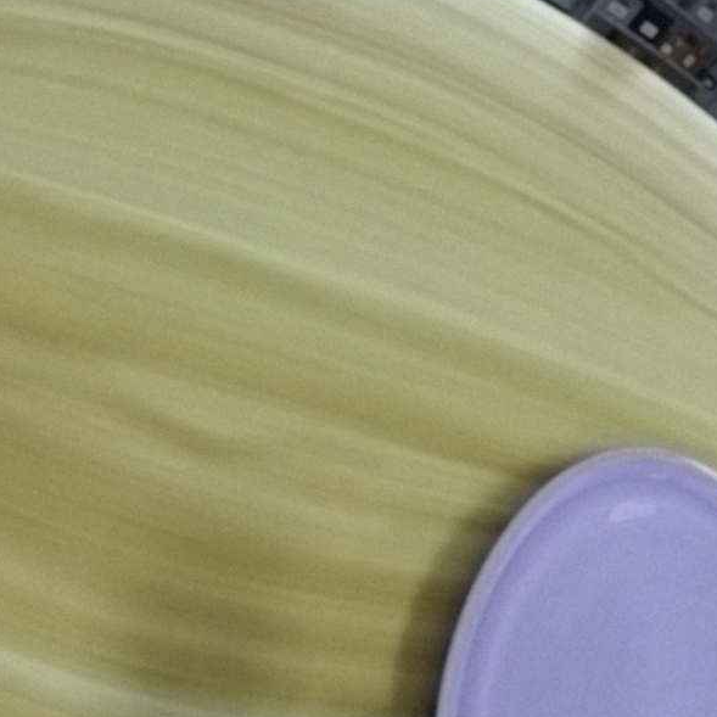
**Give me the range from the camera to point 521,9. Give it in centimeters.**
56.5 cm.

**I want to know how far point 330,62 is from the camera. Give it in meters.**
0.277 m.

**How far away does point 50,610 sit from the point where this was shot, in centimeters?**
10.0 cm.

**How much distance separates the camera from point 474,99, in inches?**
12.4 in.

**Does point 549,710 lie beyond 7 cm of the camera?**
Yes.

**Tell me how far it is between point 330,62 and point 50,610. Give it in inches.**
11.9 in.

